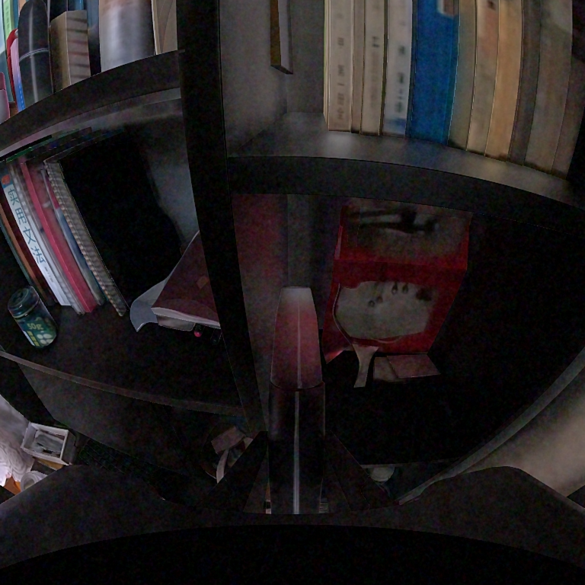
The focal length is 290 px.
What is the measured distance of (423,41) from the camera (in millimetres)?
111

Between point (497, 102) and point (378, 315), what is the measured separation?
12.15 inches

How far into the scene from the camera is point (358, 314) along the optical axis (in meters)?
0.390

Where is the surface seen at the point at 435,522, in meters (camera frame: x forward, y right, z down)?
(0.011, 0.008, 0.013)

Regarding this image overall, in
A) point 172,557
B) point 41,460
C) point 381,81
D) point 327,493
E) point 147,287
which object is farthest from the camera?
point 41,460

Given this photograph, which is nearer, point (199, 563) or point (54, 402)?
point (199, 563)

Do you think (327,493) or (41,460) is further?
(41,460)

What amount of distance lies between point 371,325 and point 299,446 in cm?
32.1

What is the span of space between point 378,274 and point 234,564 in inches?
14.11

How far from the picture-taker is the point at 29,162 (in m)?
0.178

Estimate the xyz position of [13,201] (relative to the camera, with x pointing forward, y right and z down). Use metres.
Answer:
(0.206, -0.316, -0.103)

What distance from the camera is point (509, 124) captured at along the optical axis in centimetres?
12.2

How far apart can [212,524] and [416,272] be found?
368 millimetres

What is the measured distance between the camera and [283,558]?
1.2cm

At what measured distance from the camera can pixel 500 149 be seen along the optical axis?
134 mm

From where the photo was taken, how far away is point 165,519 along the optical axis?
12mm

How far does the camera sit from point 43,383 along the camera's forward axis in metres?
0.441
